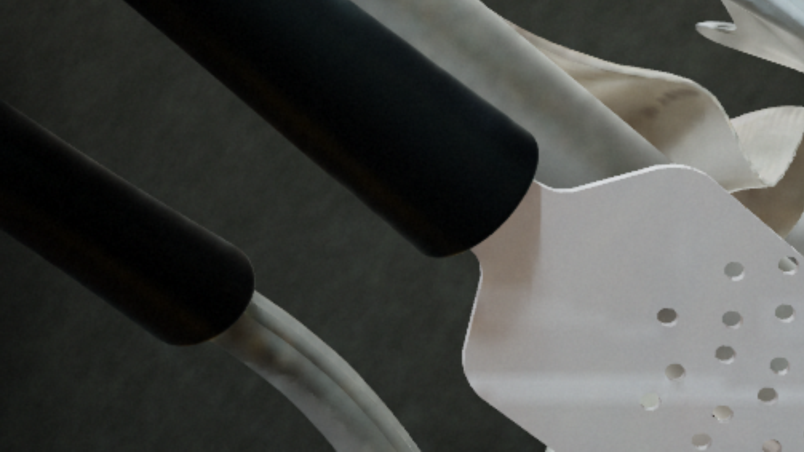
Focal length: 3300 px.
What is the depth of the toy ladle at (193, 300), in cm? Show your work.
True size ~ 1.2 cm
Edge pixels: (167, 343), (230, 242)
Size in pixels = sqrt((230 - 167)**2 + (343 - 242)**2) = 119 px
Distance from the camera = focal length * true size / size in pixels = 3300 * 1.2 / 119 = 33.3 cm
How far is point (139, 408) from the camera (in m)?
0.542
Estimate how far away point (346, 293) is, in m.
0.524
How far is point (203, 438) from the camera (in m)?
0.527
